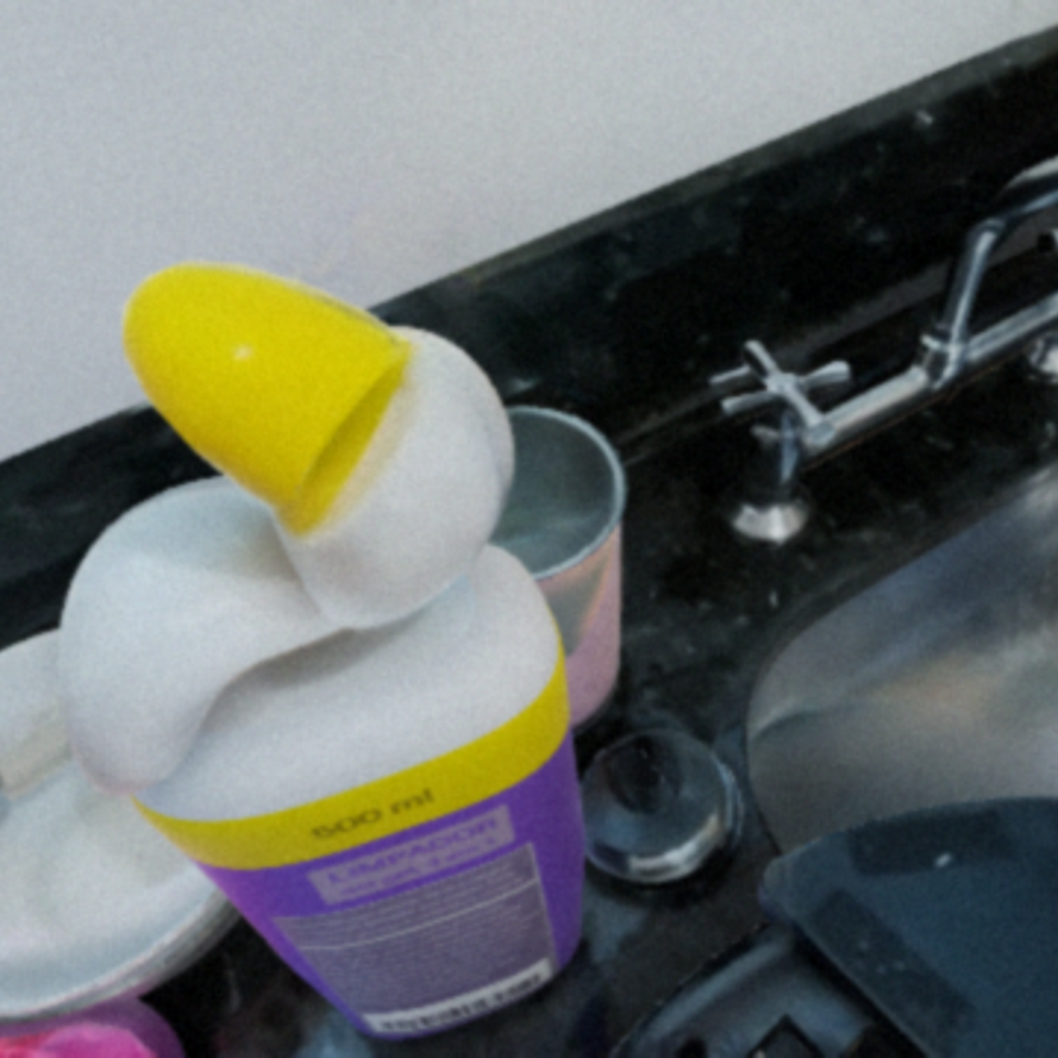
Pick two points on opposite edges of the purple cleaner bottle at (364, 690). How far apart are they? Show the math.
Real size ~ 8.8 cm
Edges: (77, 760), (560, 644)
Apparent size = sqrt((560 - 77)**2 + (760 - 644)**2) = 497 px
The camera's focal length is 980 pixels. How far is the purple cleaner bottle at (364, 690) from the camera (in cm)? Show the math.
Depth = focal length * real size / apparent size = 980 * 8.8 / 497 = 17.4 cm
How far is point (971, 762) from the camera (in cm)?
53.7
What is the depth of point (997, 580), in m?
0.554
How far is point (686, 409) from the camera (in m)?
0.487
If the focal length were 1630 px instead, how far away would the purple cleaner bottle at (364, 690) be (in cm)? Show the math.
Depth = focal length * real size / apparent size = 1630 * 8.8 / 497 = 28.9 cm
